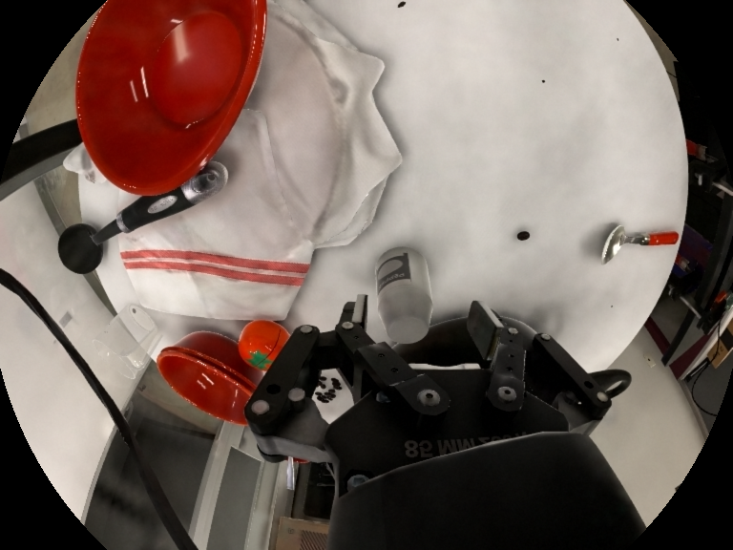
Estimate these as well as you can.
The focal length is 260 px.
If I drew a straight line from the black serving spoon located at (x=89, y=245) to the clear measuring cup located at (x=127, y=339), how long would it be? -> ~0.142 metres
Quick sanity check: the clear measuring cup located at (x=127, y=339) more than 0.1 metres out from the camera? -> Yes
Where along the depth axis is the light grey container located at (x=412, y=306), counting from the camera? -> ~0.160 metres
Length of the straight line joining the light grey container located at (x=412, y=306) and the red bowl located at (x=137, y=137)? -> ~0.236 metres
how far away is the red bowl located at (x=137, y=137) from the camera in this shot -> ~0.120 metres
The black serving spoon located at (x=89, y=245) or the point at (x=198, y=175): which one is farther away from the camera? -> The black serving spoon located at (x=89, y=245)
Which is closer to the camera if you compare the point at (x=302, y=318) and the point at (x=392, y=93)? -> The point at (x=392, y=93)
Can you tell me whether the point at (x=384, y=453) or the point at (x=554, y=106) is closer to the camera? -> The point at (x=384, y=453)
